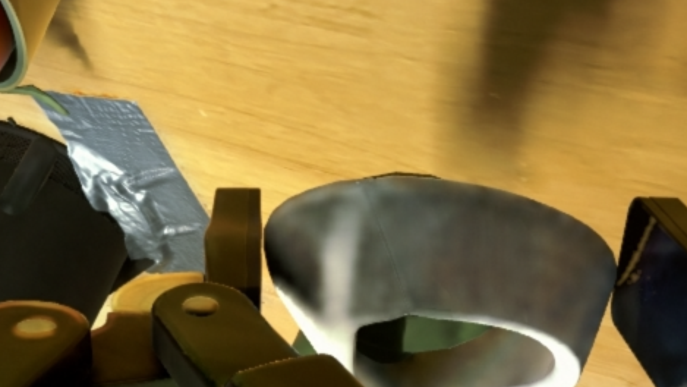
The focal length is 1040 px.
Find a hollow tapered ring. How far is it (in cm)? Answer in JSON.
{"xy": [494, 305], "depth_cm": 12.6}
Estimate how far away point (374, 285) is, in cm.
12.4
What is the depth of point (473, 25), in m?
0.250
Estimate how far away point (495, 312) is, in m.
0.126
